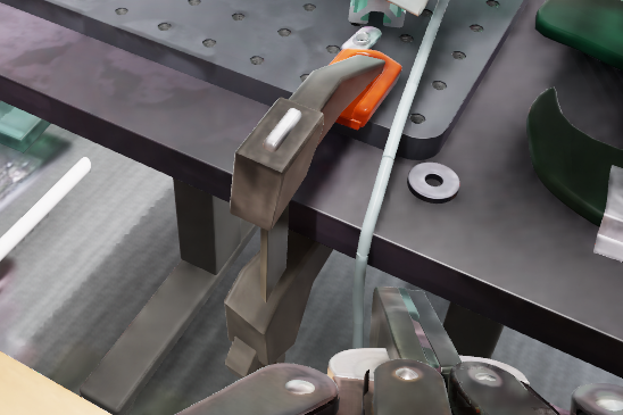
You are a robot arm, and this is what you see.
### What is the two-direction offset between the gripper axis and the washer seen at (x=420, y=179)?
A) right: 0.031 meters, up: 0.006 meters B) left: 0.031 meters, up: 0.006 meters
A) right: 0.031 meters, up: 0.006 meters

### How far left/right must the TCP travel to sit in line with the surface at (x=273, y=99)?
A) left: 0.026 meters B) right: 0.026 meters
A) left: 0.026 meters

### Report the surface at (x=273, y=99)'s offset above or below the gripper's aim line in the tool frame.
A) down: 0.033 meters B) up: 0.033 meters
B) up: 0.033 meters

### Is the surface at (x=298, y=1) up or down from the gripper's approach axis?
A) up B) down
A) up

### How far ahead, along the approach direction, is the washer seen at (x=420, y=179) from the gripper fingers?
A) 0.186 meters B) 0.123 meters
B) 0.123 meters

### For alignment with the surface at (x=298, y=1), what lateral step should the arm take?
left: 0.013 meters

